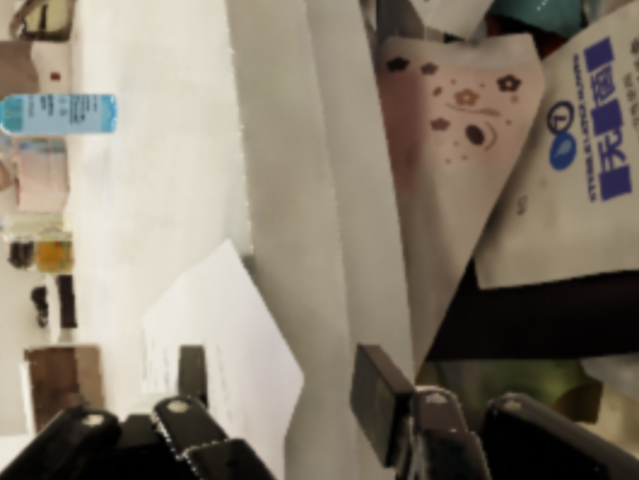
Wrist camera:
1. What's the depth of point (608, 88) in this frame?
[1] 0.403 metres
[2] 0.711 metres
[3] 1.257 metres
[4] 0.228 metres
4
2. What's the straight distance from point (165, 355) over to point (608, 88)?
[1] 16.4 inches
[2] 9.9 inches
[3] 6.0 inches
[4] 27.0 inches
2
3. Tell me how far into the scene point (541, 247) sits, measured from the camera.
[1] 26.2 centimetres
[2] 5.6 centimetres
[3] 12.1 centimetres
1
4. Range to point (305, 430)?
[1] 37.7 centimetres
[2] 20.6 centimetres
2
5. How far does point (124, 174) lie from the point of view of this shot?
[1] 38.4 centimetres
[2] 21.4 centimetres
1
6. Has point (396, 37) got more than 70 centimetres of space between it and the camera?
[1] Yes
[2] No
2
